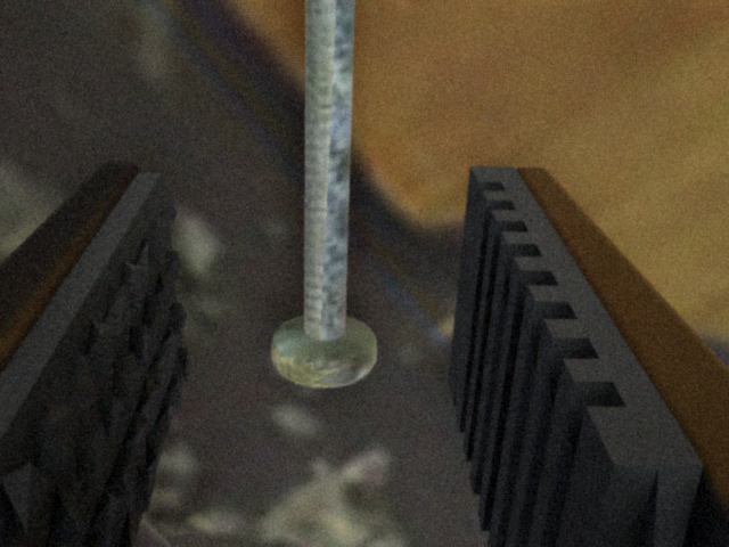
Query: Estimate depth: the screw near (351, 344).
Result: 3.2 inches
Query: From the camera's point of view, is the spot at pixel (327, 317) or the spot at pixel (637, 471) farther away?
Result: The spot at pixel (327, 317)
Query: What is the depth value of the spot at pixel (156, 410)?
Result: 2.4 inches
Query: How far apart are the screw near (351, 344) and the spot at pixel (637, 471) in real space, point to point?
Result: 2.0 inches
